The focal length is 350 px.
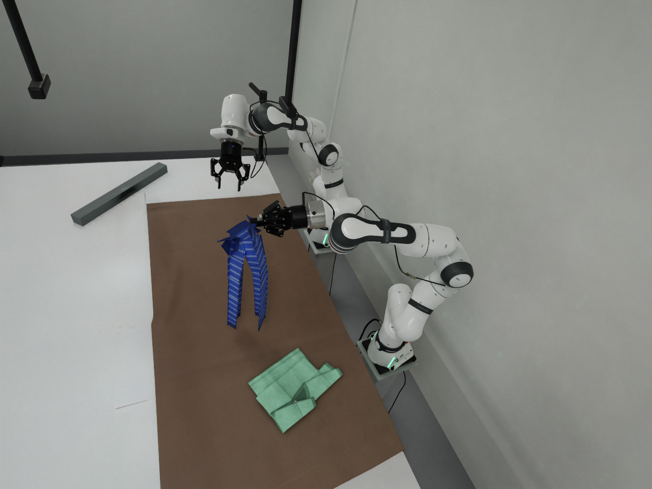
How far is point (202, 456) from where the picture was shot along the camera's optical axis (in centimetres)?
113.9

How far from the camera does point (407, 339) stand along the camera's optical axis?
133.6cm

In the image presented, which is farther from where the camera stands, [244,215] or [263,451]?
[244,215]

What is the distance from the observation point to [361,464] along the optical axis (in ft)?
3.939

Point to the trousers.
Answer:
[251, 248]

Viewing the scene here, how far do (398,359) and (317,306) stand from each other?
1.479 feet

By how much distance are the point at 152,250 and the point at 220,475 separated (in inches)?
42.16

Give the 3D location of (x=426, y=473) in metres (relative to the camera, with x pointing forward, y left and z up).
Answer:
(1.902, -0.542, -1.239)

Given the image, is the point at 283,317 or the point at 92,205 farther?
the point at 92,205

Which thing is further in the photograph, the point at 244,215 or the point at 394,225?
the point at 244,215

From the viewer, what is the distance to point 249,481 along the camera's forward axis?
3.645 feet

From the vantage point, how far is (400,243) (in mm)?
1049

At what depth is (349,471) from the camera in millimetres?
1178

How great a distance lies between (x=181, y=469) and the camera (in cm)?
110.3

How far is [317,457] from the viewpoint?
119.3cm

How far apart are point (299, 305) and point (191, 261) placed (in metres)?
0.577

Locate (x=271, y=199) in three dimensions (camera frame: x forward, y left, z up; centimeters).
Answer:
(218.5, 34.0, 27.7)

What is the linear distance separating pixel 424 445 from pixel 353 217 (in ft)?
5.412
